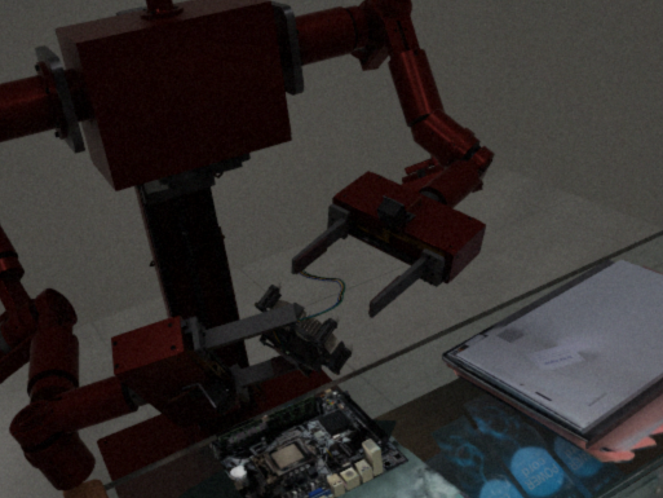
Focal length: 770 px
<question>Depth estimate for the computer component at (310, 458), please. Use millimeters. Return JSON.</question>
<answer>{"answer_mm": 898}</answer>
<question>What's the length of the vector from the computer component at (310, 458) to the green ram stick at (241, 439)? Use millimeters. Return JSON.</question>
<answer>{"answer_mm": 91}</answer>
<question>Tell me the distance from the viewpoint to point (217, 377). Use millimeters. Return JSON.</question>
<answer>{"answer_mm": 797}</answer>
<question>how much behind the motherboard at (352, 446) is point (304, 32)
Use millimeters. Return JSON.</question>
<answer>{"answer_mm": 361}</answer>
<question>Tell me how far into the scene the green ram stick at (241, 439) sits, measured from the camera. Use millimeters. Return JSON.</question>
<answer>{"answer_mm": 926}</answer>
